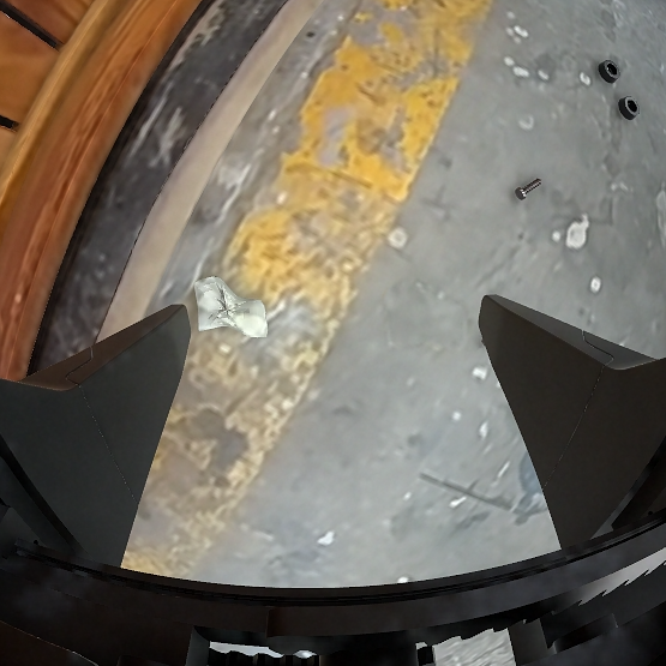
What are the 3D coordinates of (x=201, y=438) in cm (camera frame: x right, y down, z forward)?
(-7.5, 6.3, 21.6)

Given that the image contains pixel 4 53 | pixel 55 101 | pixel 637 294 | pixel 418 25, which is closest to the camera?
pixel 4 53

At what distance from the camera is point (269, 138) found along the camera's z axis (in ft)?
0.622

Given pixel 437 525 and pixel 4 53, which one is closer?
pixel 4 53

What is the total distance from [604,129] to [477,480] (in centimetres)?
22.8

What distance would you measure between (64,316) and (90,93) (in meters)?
0.135

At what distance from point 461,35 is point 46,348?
32.6 centimetres

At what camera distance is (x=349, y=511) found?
0.221 meters

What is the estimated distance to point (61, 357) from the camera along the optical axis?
20.8cm

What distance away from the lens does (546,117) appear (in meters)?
0.184

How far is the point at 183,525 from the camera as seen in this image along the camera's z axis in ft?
0.745

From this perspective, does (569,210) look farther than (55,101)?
Yes

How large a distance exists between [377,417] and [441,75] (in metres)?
0.193

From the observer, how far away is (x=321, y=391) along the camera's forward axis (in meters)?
0.210

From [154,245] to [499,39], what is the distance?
0.238 meters

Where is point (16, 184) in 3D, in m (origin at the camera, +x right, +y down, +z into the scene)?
(-0.173, -0.078, 0.154)

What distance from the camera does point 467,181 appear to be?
0.628ft

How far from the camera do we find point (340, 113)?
0.613 feet

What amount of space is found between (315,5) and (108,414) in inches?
9.27

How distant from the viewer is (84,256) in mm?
198

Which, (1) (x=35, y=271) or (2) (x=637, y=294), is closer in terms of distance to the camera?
(1) (x=35, y=271)

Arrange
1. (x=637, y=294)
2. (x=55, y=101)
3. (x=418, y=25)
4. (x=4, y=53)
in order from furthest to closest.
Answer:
(x=637, y=294) → (x=418, y=25) → (x=55, y=101) → (x=4, y=53)

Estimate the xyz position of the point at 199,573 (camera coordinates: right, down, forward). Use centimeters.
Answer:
(-8.7, 17.3, 23.4)
